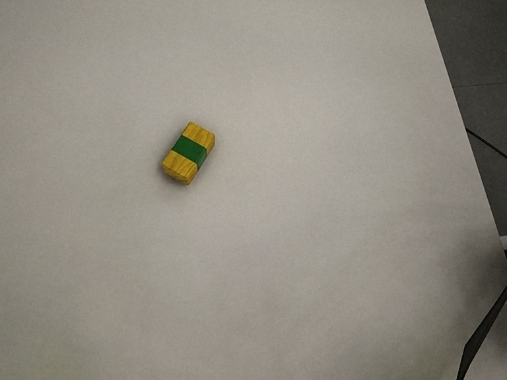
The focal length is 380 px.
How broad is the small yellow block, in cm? Roughly 2.9 cm.
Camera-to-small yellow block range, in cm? Roughly 31.4 cm.
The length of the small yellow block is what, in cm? Roughly 4.9 cm.
